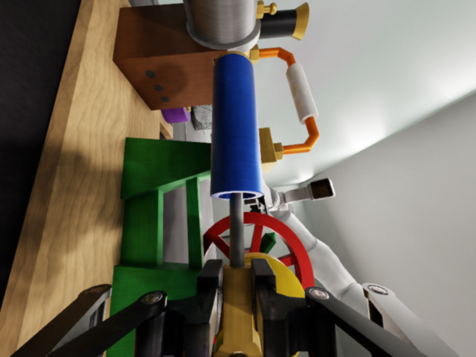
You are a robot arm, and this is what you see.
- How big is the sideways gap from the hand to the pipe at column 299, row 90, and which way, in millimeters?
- right by 57 mm
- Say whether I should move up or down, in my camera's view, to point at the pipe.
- up
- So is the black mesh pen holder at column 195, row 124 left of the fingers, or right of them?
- left
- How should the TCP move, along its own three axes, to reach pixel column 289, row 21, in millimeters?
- right by 57 mm; up by 231 mm; forward by 63 mm
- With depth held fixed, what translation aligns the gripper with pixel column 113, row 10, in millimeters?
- left by 106 mm; up by 197 mm
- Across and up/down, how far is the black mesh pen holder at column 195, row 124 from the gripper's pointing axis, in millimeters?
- left by 124 mm; up by 256 mm
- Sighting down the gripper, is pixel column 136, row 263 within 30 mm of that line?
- no
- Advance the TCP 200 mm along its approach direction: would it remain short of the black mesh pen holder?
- yes
